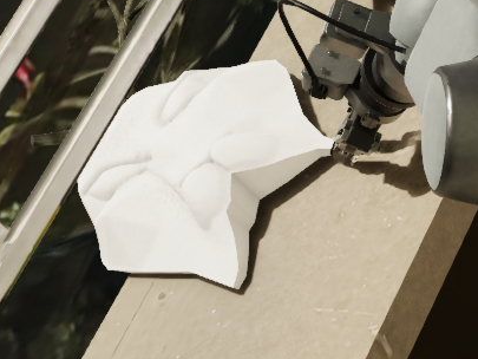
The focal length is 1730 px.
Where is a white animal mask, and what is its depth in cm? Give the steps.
Pixel: (165, 213)
Endpoints: (128, 272), (274, 60)
Size in pixels = √((274 − 128)² + (272 − 60)²) = 257 px
Physical size ≈ 28.1 cm
Distance = focal length × physical size / size in pixels = 1730 × 28.1 / 257 = 189.2 cm
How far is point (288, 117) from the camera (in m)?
1.814
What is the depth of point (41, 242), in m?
3.074
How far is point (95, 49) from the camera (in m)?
3.394
